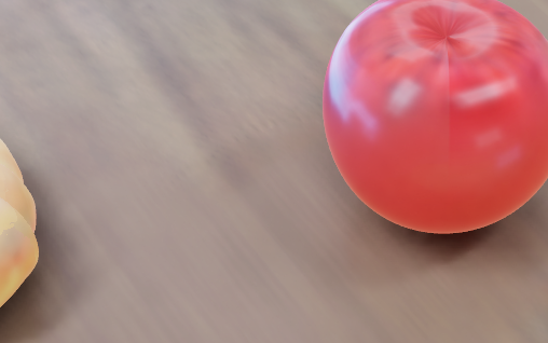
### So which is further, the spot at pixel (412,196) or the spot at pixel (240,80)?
spot at pixel (240,80)

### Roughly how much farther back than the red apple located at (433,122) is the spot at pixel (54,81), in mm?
64

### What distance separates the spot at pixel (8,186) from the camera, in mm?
307

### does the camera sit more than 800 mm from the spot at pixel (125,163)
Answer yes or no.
no

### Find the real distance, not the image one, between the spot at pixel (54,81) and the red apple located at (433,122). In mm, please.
98

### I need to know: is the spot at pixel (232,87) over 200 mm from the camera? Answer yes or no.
yes

